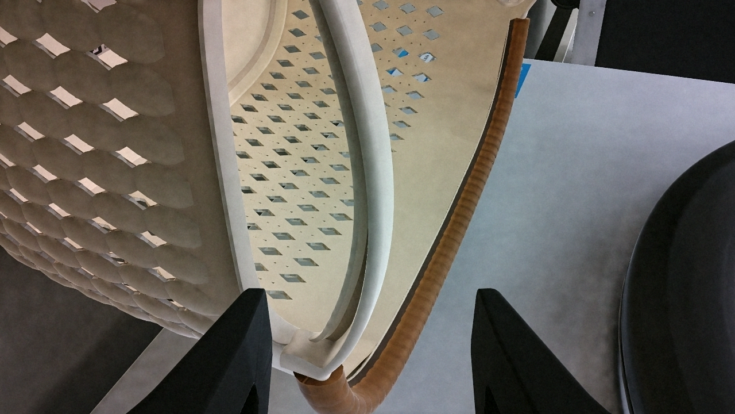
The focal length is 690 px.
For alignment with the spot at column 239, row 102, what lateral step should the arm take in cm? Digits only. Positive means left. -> 7.4
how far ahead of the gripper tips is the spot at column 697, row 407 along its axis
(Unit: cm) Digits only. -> 7.2
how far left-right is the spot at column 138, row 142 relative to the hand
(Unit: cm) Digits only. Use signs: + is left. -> 5.4
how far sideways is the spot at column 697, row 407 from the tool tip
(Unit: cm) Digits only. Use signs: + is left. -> -11.3
